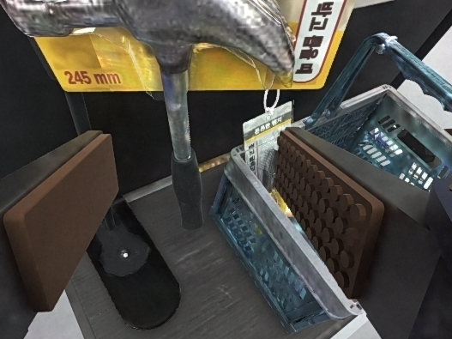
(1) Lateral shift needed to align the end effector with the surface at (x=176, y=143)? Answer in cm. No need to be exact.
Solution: The left/right gap between the gripper fingers and the surface at (x=176, y=143) measures 1 cm left.
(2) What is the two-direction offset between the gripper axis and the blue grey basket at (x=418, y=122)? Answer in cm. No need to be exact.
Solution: In the gripper frame, pointing the fingers straight at the blue grey basket at (x=418, y=122) calls for a shift of 32 cm right and 5 cm down.
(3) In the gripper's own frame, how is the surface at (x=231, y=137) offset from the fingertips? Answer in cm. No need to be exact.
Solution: The fingertips will meet the surface at (x=231, y=137) after a gripper-frame move of 6 cm right, 9 cm down and 37 cm forward.
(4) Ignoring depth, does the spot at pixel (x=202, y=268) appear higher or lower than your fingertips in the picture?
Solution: The spot at pixel (x=202, y=268) is lower in the picture.
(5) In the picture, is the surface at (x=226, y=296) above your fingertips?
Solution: No.
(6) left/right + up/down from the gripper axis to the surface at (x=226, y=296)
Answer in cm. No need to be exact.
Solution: The sideways and vertical offset from the gripper's axis to the surface at (x=226, y=296) is 4 cm right and 26 cm down.
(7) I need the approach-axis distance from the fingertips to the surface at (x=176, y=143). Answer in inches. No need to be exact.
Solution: The surface at (x=176, y=143) lies ahead of the gripper tips, along the gripper axis, by 3 in.
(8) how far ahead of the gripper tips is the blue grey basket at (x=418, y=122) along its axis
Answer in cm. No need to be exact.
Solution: The along-axis distance from the fingertips to the blue grey basket at (x=418, y=122) works out to 30 cm.
